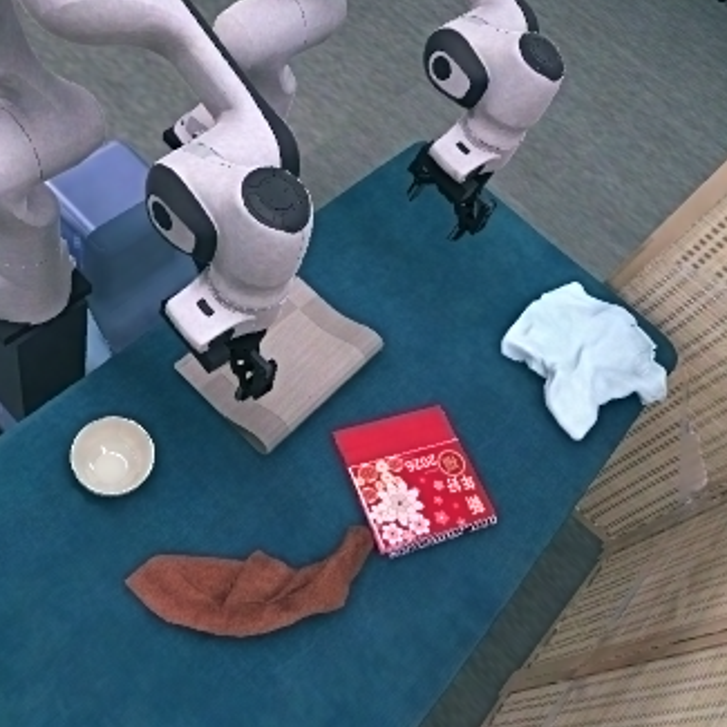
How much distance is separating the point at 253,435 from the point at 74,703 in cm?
45.0

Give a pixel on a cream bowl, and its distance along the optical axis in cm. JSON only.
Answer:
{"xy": [126, 466], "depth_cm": 116.0}

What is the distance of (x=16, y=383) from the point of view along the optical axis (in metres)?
1.33

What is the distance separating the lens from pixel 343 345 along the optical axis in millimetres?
1352

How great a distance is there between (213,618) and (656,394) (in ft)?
3.01

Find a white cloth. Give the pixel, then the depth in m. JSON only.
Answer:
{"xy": [558, 327], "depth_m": 1.536}

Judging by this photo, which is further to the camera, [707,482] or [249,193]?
[707,482]

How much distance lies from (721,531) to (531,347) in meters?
0.59

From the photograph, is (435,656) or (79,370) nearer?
(435,656)

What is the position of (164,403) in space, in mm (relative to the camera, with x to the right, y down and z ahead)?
(-322, 63, 1232)

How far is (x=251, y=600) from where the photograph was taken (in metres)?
1.11

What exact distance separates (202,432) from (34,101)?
558 mm

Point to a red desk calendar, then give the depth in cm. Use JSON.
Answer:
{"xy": [417, 502], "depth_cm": 128.2}

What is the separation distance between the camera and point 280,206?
70.6 centimetres

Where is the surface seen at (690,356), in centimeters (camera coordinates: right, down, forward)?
(65.8, -1.9, 167.2)

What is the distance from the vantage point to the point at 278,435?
122.9 centimetres

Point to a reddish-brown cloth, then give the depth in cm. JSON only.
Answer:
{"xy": [204, 593], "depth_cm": 110.5}

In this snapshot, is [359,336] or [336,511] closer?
[336,511]

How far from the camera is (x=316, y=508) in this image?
1.23 meters

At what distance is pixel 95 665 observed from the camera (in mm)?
1031

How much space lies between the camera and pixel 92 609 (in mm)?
1061
